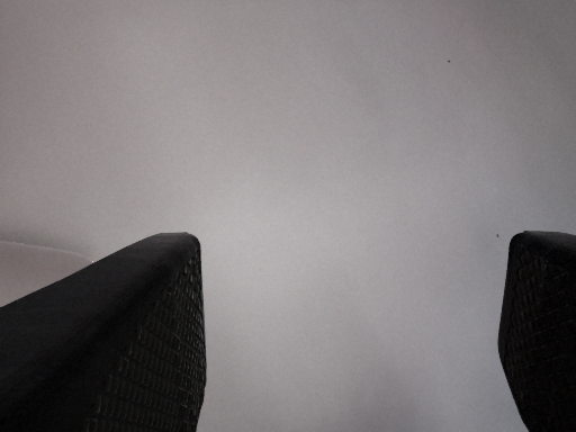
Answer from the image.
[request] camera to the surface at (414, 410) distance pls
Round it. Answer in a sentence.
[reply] The distance from the camera to the surface at (414, 410) comes out to 32 cm.
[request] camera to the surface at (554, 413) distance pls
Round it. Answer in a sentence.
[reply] The distance from the camera to the surface at (554, 413) comes out to 6 cm.
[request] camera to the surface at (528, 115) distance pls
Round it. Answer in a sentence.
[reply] The distance from the camera to the surface at (528, 115) comes out to 50 cm.
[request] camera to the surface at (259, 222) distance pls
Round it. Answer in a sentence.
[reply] The distance from the camera to the surface at (259, 222) comes out to 32 cm.
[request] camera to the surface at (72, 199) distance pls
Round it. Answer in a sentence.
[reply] The distance from the camera to the surface at (72, 199) comes out to 27 cm.
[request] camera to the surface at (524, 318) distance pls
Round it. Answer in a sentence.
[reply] The distance from the camera to the surface at (524, 318) comes out to 7 cm.
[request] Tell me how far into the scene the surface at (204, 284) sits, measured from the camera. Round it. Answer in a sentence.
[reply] Seen from the camera, the surface at (204, 284) lies at a depth of 29 cm.
